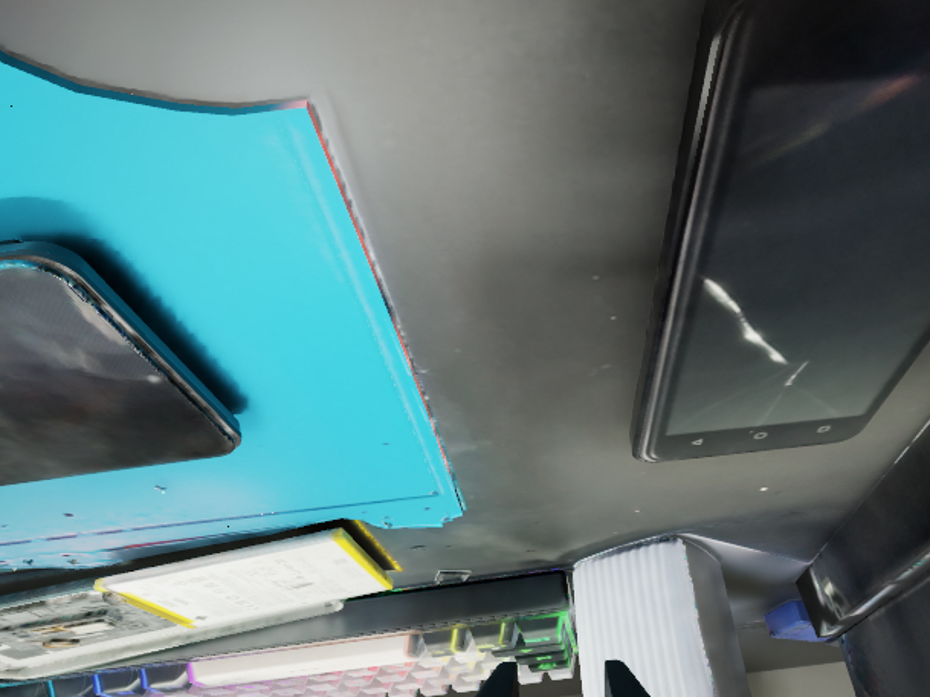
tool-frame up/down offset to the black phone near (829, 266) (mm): 66 up
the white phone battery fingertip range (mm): 197
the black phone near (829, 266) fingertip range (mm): 106
